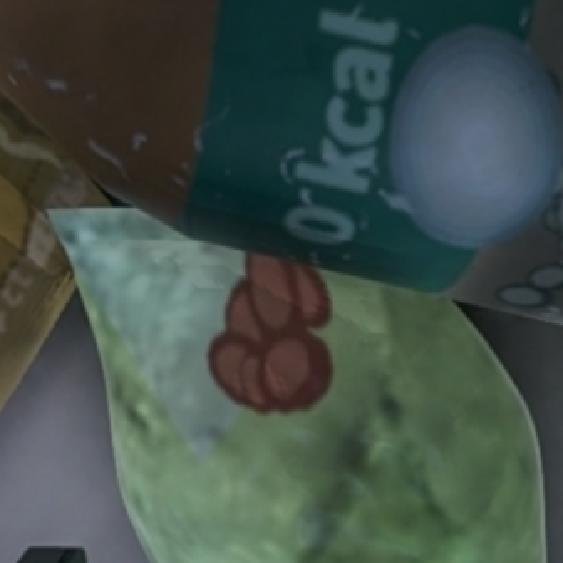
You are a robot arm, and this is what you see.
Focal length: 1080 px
Along the camera's viewing axis, the surface at (x=156, y=258) is 18 cm out.
Along the camera's viewing axis, the surface at (x=401, y=61) is 13 cm out.
Along the camera's viewing axis, the surface at (x=196, y=289) is 17 cm out.
Along the camera's viewing axis, the light green snack bag seen at (x=262, y=419) is 16 cm out.
Along the camera's viewing axis, the surface at (x=220, y=96) is 13 cm out.
Along the camera's viewing axis, the surface at (x=9, y=275) is 17 cm out.
